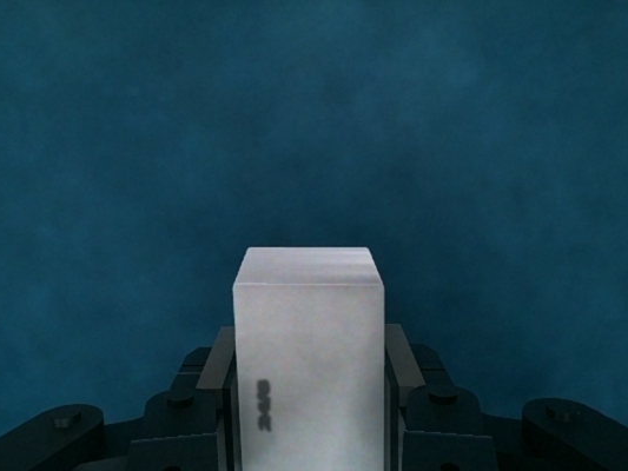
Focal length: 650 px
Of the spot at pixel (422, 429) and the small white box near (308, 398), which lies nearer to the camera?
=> spot at pixel (422, 429)
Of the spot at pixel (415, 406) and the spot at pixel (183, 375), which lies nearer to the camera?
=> spot at pixel (415, 406)
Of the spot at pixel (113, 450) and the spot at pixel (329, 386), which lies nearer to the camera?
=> spot at pixel (113, 450)
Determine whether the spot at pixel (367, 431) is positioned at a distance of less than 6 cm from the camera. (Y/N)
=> N
